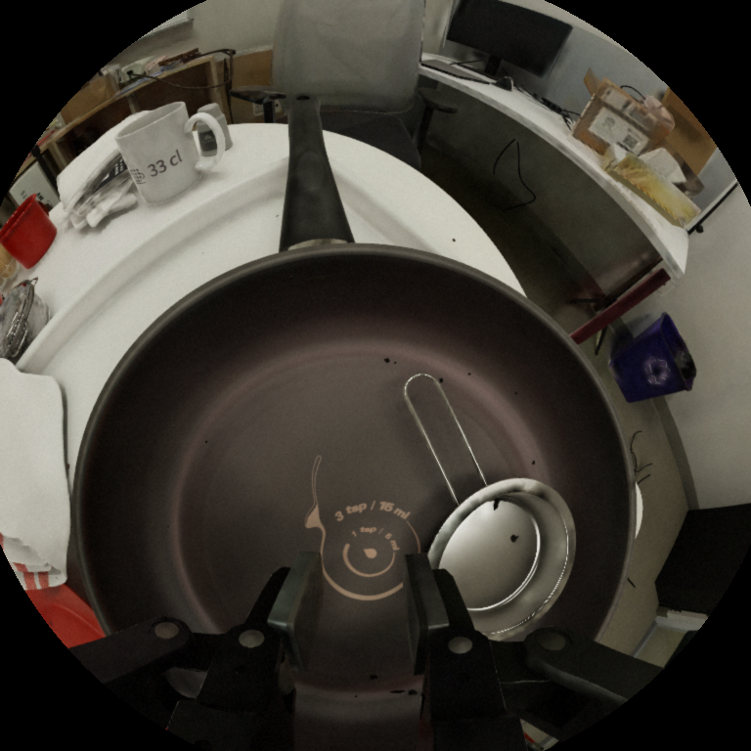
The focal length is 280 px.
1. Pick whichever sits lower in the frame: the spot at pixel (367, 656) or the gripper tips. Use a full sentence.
In the frame, the spot at pixel (367, 656) appears lower than the gripper tips.
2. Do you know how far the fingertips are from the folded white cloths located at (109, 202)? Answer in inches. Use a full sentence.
The folded white cloths located at (109, 202) are located 16.7 inches from the end effector's fingertips.
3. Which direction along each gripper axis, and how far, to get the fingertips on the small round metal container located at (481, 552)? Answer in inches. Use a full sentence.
Using the gripper's own axes, the move from the fingertips to the small round metal container located at (481, 552) is 2.7 inches to the right, 1.5 inches down and 2.5 inches forward.
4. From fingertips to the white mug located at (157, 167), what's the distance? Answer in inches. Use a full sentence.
The white mug located at (157, 167) lies roughly 14.2 inches from the fingertips.
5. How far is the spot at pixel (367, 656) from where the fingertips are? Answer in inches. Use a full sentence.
From the end effector fingertips to the spot at pixel (367, 656) it is 4.2 inches.
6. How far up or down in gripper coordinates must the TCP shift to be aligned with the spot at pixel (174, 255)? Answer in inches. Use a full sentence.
In the gripper frame, the vertical correction needed to align with the spot at pixel (174, 255) is 6.9 inches up.
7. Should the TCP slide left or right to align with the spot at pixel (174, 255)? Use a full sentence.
To reach the spot at pixel (174, 255), the hand has to go left.
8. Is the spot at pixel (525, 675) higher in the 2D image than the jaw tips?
No.
